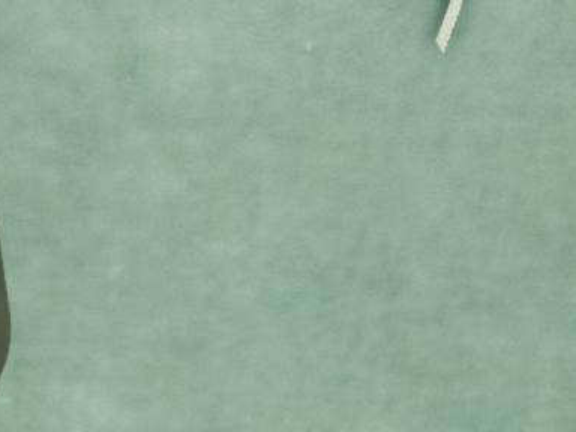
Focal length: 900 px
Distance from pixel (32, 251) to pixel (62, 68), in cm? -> 10.0
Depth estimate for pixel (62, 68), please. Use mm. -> 412
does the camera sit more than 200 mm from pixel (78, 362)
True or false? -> True.
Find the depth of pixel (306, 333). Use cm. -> 48.3
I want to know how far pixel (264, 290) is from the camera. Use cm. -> 46.9
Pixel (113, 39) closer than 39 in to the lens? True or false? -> True.
